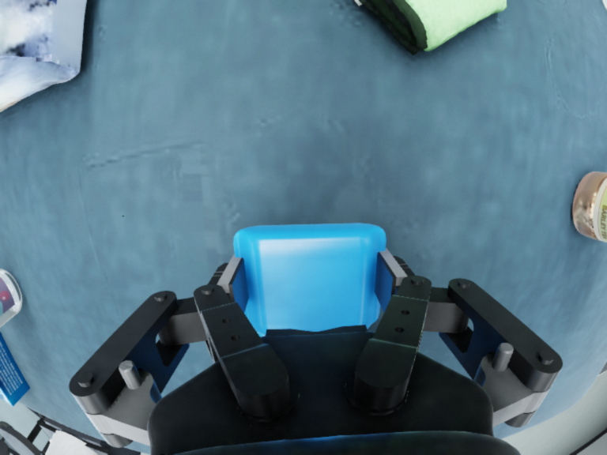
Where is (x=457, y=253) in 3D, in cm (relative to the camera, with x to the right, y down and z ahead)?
(11.9, 2.1, 20.4)

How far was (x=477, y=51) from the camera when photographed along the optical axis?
0.159 m

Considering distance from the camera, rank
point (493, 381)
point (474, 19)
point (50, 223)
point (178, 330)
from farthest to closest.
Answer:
point (50, 223) → point (474, 19) → point (178, 330) → point (493, 381)

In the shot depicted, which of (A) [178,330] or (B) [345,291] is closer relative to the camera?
(A) [178,330]

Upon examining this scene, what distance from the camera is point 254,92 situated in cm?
16.7

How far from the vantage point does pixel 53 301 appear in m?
0.210

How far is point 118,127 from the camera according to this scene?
169 mm

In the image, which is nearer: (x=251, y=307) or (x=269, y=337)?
(x=269, y=337)

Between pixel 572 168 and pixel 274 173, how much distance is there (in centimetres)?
26.8

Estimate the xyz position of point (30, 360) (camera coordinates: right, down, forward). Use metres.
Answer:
(-0.367, 0.179, 0.240)

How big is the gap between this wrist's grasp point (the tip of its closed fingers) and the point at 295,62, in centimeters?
12.5

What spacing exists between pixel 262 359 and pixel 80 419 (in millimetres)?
460

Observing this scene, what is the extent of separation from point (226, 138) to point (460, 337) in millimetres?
168

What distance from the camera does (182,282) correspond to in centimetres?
20.5

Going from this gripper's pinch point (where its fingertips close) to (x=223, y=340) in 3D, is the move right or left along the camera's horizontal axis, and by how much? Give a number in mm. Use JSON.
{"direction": "left", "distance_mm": 25}

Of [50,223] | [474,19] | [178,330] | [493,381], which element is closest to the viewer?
[493,381]

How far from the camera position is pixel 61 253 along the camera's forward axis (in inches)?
7.71

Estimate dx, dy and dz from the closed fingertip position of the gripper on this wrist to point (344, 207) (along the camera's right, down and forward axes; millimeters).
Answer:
(23, -35, 39)

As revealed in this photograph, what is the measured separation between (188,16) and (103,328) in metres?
0.270

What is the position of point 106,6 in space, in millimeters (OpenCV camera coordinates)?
(-148, -166, 139)

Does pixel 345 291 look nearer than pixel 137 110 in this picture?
Yes

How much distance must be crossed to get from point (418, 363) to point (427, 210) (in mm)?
147

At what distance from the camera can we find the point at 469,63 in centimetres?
16.2

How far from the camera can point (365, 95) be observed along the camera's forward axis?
0.557 feet

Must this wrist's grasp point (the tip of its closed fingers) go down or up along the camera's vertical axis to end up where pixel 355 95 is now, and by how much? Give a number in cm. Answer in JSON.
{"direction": "up", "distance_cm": 10.5}

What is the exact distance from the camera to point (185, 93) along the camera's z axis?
165 millimetres

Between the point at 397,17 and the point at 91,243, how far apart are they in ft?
0.901
